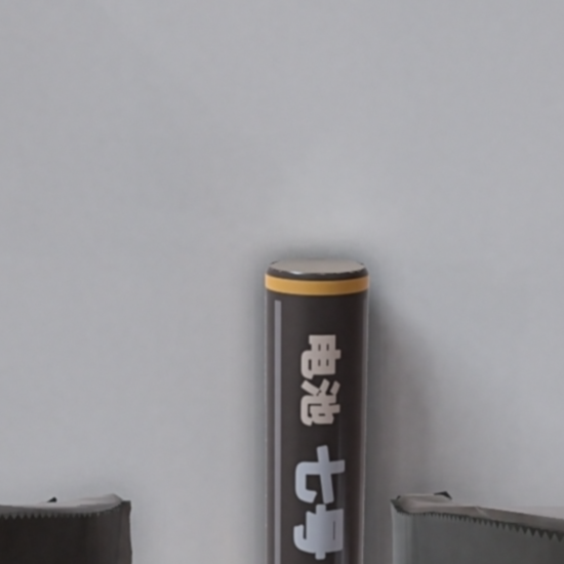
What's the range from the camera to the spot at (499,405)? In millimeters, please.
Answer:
113 mm
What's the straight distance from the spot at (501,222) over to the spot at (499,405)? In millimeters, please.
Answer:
19 mm
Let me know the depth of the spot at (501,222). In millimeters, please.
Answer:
110 mm
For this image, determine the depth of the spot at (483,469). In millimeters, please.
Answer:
114 mm
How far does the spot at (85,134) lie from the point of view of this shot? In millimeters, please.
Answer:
109 mm
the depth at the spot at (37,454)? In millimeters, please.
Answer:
114 mm
